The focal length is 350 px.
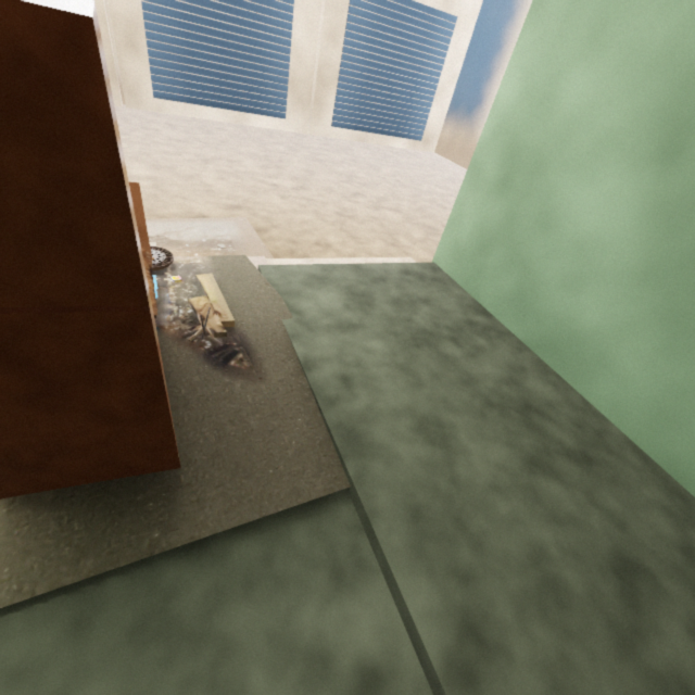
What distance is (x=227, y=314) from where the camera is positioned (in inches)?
49.66

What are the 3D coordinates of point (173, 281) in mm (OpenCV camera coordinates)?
(-692, -261, 1390)

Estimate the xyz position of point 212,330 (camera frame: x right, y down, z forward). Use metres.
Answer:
(-0.459, -0.057, 1.189)

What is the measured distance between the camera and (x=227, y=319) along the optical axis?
1.24 m

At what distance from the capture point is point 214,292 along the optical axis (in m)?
1.35

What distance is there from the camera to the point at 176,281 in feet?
4.58

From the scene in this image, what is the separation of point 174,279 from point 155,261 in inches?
4.81

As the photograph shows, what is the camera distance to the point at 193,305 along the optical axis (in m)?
1.26

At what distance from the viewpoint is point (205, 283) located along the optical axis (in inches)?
54.26

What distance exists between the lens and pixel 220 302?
4.288 feet

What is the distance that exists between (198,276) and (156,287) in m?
0.18

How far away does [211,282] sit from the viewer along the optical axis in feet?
4.56

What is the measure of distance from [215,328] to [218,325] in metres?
0.02
